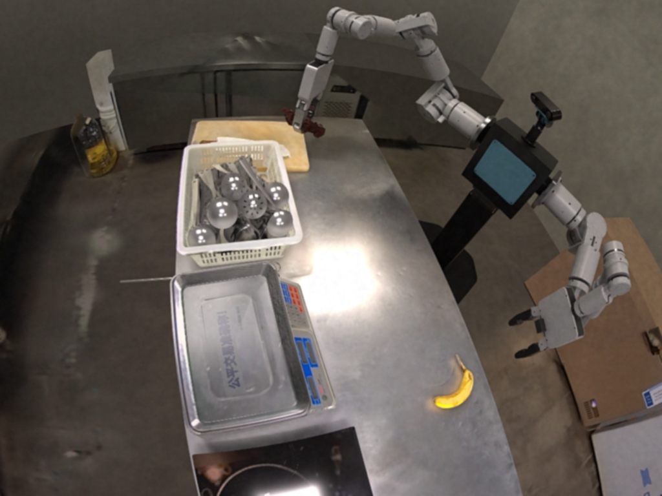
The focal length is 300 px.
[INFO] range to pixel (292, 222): 75.2 cm
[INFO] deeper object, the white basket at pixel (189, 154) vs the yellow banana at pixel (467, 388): the white basket
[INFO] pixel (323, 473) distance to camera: 49.1 cm
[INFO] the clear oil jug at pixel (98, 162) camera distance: 170.3 cm
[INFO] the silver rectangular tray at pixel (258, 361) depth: 54.5 cm
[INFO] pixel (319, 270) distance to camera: 83.9 cm
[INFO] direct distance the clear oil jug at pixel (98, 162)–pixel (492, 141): 245.7 cm
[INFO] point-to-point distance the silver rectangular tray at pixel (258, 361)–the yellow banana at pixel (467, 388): 54.4 cm
